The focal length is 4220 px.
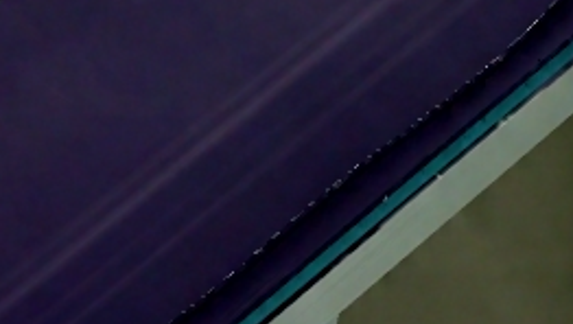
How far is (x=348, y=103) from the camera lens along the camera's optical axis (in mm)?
1228

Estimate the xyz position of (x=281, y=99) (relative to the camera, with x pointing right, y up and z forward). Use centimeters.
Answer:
(-0.2, 1.8, 122.6)

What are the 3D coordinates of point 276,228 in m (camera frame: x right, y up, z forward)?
(-0.003, -0.019, 1.192)

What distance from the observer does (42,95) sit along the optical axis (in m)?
1.22

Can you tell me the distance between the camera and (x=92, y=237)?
118.3 cm

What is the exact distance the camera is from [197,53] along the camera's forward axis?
48.64 inches

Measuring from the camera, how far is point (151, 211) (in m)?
1.19

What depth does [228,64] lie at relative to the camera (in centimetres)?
123.4

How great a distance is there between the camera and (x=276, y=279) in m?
1.18

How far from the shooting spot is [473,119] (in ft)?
4.03

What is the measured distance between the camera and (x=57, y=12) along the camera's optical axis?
4.071 feet

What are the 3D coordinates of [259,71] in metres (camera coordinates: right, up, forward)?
(-0.008, 0.027, 1.233)
